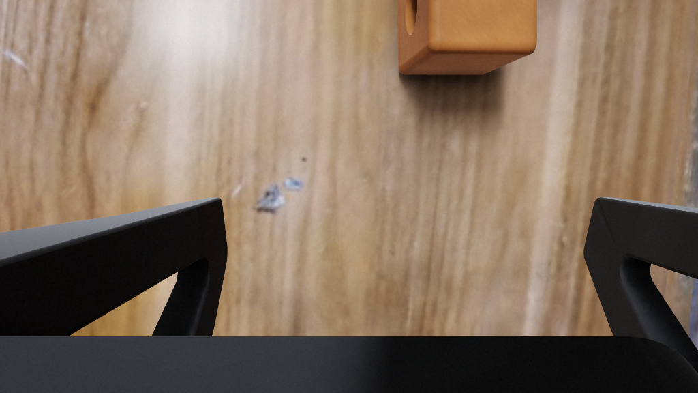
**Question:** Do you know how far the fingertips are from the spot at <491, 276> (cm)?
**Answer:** 15.8cm.

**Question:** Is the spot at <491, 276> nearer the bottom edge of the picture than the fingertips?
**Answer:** Yes.

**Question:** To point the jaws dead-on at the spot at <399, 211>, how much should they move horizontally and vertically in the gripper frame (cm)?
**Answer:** Move the gripper 1.1cm right and 6.0cm down.

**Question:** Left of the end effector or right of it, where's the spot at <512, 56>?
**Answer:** I'd say right.

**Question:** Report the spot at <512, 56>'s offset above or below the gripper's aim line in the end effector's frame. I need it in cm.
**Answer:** Just 1.5cm up.

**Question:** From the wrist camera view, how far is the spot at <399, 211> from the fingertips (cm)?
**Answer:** Something like 13.7cm.

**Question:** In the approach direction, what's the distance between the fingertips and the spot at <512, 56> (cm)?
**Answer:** That'd be 10.6cm.

